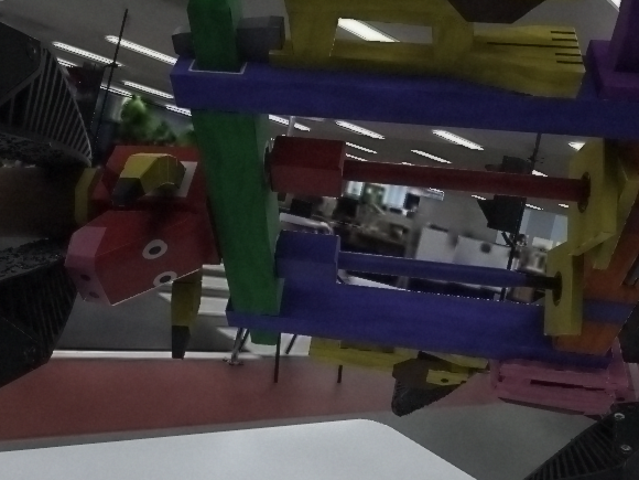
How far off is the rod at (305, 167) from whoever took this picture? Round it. 6 inches
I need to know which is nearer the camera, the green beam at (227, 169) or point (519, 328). the green beam at (227, 169)
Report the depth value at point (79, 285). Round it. 7 inches
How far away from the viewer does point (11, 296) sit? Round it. 6 inches
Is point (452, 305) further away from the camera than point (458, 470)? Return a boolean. false
